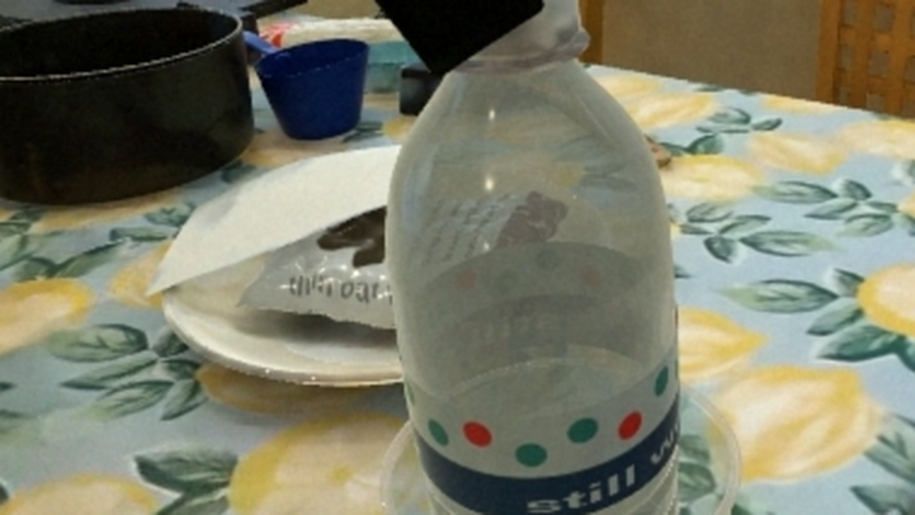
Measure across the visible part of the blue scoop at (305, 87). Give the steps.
Actual span: about 7.1 cm
Edges: (261, 84), (363, 93)
Span in pixels = sqrt((363 - 261)^2 + (93 - 84)^2) = 102 px
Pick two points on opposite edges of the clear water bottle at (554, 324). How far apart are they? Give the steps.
Actual span: about 6.2 cm
Edges: (397, 340), (677, 312)
Span in pixels = sqrt((677 - 397)^2 + (340 - 312)^2) = 281 px
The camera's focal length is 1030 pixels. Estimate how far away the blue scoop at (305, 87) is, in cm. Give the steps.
Depth = focal length * actual span / span in pixels = 1030 * 7.1 / 102 = 71.7 cm
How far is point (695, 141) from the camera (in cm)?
73.1
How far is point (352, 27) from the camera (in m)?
0.976
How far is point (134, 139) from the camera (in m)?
0.640
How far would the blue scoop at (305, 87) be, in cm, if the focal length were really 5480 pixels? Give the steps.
Depth = focal length * actual span / span in pixels = 5480 * 7.1 / 102 = 381.5 cm
